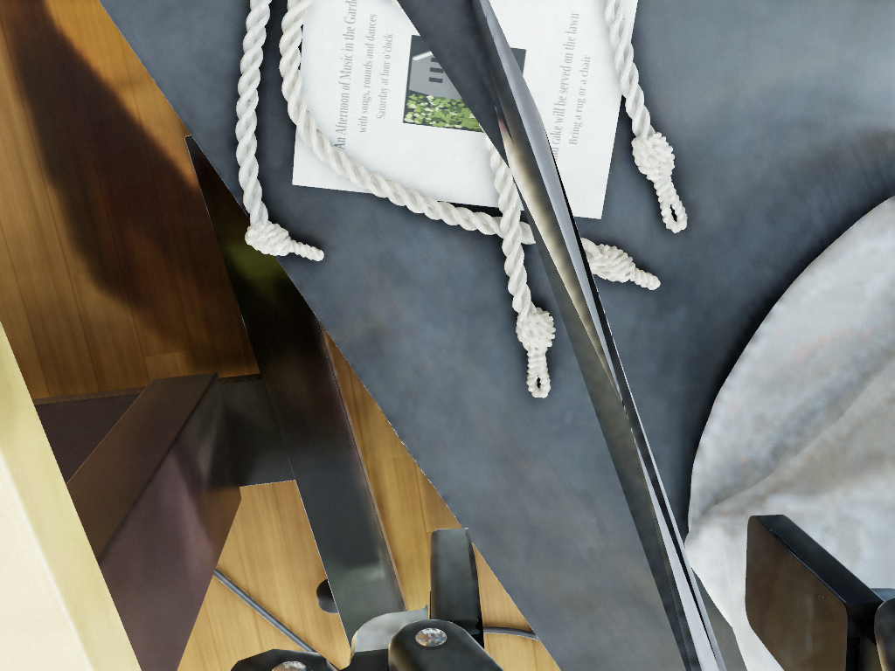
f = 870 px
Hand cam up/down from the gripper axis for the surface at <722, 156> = up
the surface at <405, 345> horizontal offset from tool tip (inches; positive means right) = -1.7
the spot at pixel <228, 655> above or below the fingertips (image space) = below
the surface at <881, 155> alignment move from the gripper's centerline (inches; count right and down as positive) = 9.2, -3.4
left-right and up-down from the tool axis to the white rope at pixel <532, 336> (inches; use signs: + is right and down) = 1.2, 0.7
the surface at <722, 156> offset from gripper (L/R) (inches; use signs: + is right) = 5.5
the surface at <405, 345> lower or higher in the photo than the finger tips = higher
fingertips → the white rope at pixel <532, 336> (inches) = 13.3
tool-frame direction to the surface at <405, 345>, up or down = down
